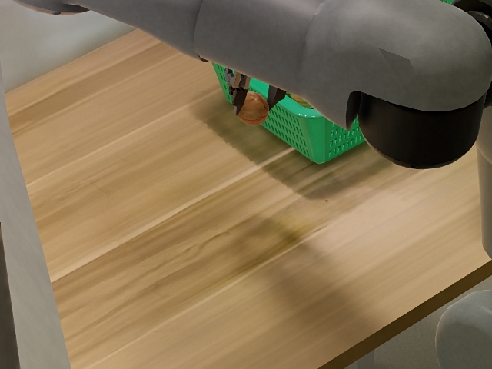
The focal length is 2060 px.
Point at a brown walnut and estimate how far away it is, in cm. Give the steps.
Location: (250, 114)
Edges: (248, 125), (261, 95)
Apparent size = √((261 - 248)² + (125 - 95)²) = 33 px
True size ≈ 3.6 cm
Depth = focal length · true size / apparent size = 2060 · 3.6 / 33 = 224.7 cm
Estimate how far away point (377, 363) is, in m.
3.273
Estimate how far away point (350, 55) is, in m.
1.630
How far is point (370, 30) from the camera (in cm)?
163.1
